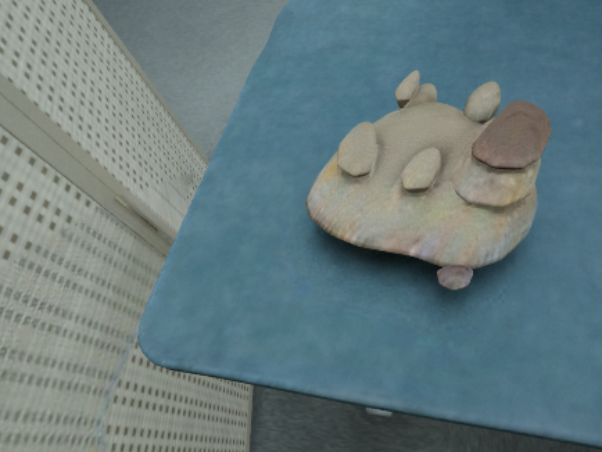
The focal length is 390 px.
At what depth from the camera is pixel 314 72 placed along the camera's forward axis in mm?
637

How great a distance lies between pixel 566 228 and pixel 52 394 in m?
0.63

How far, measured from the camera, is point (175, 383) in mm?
747

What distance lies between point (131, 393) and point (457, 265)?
547 mm

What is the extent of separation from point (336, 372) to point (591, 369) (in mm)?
235

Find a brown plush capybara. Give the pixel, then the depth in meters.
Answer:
(423, 190), 0.356 meters

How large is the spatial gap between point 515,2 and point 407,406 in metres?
0.64

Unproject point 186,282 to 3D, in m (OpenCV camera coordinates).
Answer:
(-0.136, 0.069, 0.493)

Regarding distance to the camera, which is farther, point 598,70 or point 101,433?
point 101,433

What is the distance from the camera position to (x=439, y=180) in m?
0.35

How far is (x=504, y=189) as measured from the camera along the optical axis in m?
0.32

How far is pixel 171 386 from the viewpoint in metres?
0.73

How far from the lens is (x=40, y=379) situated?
0.50 meters

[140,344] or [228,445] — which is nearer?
[140,344]

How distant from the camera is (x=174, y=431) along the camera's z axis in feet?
2.37

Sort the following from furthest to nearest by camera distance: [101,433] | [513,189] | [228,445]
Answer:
1. [228,445]
2. [101,433]
3. [513,189]

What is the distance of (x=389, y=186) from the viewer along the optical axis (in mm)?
373

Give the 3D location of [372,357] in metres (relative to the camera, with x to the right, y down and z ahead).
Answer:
(0.073, 0.132, 0.382)
